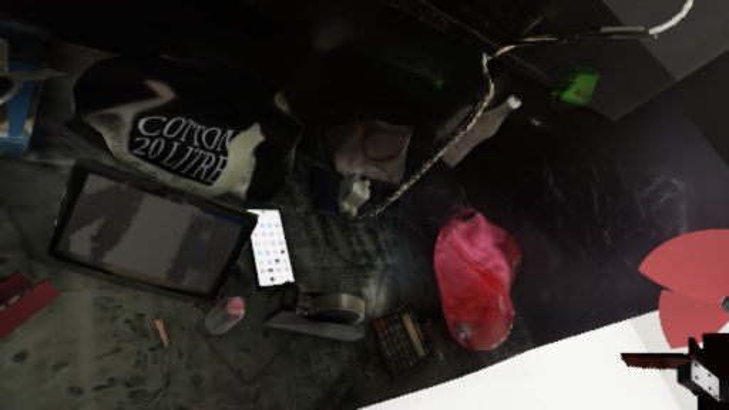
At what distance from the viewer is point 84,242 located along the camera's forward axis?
1.755 feet

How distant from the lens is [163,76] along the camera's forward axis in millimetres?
607

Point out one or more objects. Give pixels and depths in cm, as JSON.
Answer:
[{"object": "black cotton bag", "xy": [165, 97], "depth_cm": 60.3}, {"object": "black tablet", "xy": [98, 209], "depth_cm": 52.7}, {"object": "tape roll", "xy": [331, 301], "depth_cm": 64.5}, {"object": "pink plastic bag", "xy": [466, 265], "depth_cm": 98.1}, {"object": "tape dispenser", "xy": [292, 296], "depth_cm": 63.3}, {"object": "calculator", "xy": [393, 339], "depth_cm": 79.9}]

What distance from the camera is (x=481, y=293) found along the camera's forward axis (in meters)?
0.901

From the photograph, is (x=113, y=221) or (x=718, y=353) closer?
(x=718, y=353)

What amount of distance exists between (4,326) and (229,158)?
41.3cm

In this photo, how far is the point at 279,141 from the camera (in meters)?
0.705

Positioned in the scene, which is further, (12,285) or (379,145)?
(379,145)

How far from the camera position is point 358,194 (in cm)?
87.2

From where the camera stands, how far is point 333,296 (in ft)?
2.130

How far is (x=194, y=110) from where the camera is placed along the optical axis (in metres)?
0.622

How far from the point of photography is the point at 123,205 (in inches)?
21.04

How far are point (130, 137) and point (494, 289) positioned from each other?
84.0 cm

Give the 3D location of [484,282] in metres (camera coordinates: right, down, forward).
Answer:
(0.302, 0.195, 0.934)

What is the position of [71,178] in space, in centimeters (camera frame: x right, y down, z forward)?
(-39.7, -3.6, 50.5)

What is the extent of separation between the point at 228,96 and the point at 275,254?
0.308 m

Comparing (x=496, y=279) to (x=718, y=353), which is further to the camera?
(x=496, y=279)

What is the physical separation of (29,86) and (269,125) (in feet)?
1.338
